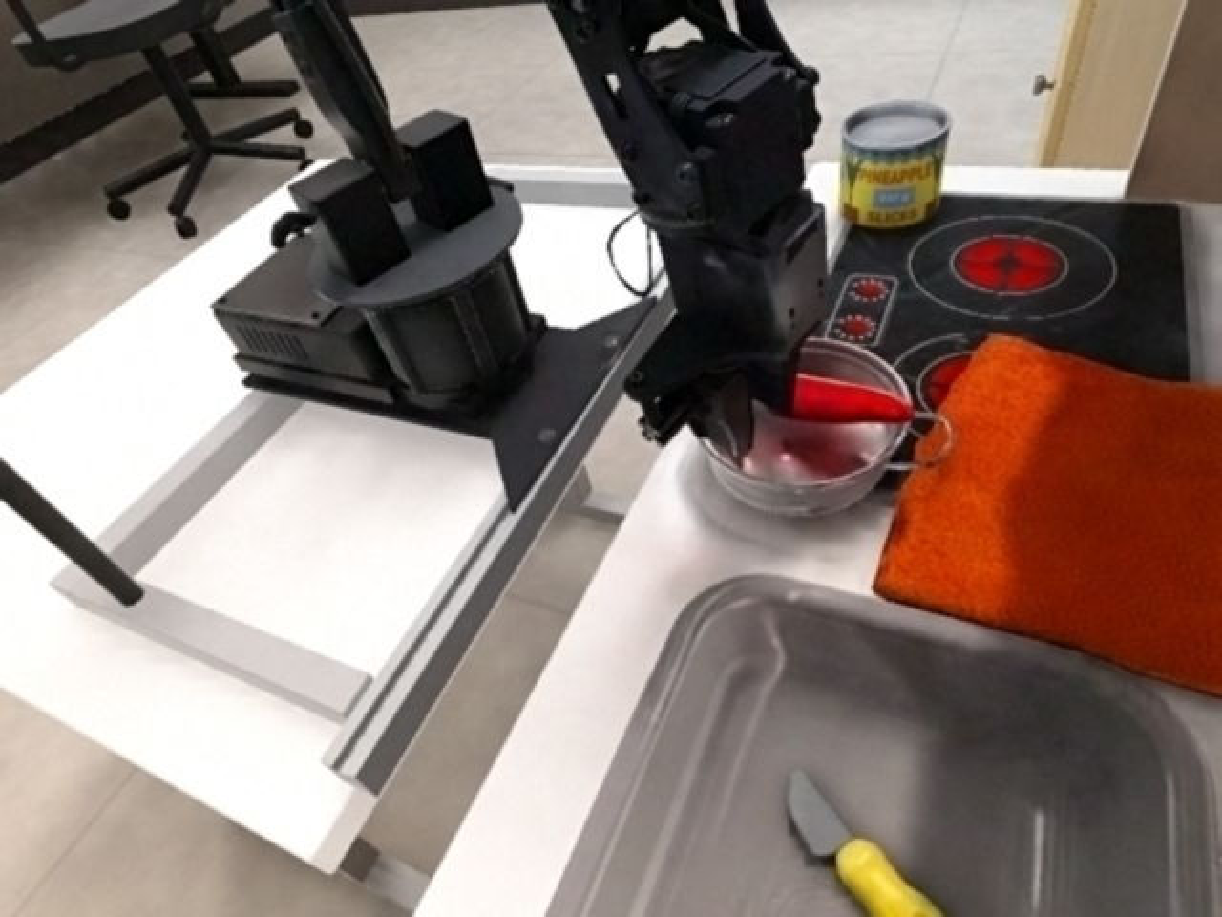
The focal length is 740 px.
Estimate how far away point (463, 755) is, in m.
0.838
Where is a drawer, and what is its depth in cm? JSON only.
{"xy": [1079, 20], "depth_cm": 72.1}
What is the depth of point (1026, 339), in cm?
38.2
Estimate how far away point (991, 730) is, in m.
0.298
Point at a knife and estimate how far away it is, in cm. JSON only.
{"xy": [877, 872], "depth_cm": 26.3}
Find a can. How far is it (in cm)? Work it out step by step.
Position in the image: (873, 188)
Opposite edges: (840, 180), (941, 180)
Span in pixels = 941 - 840 = 101 px
Real span: about 6.0 cm
Distance from the camera = focal length * real span / span in pixels = 740 * 6.0 / 101 = 44.0 cm
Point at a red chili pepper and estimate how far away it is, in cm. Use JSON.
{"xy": [875, 405], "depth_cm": 32.0}
